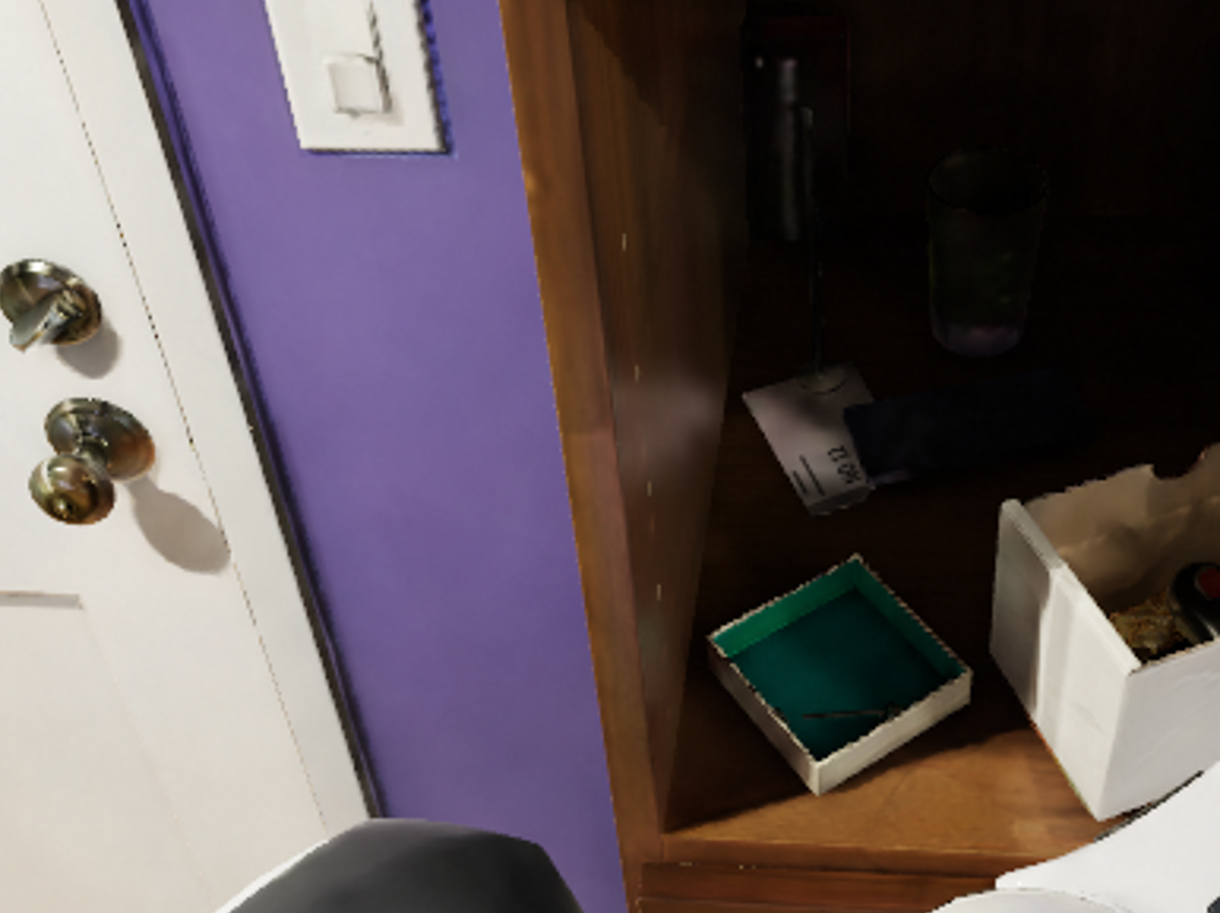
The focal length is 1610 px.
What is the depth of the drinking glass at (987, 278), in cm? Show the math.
True span ≈ 9.7 cm
Edges: (987, 146), (987, 356)
Apparent span = 356 - 146 = 210 px
Depth = focal length * true span / apparent span = 1610 * 9.7 / 210 = 74.4 cm
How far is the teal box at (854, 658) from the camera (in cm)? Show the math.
True span ≈ 7.3 cm
Edges: (755, 721), (919, 618)
Apparent span = sqrt((919 - 755)^2 + (721 - 618)^2) = 194 px
Depth = focal length * true span / apparent span = 1610 * 7.3 / 194 = 60.6 cm
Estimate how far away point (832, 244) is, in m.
0.83
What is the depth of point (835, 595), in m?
0.64
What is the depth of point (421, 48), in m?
0.82
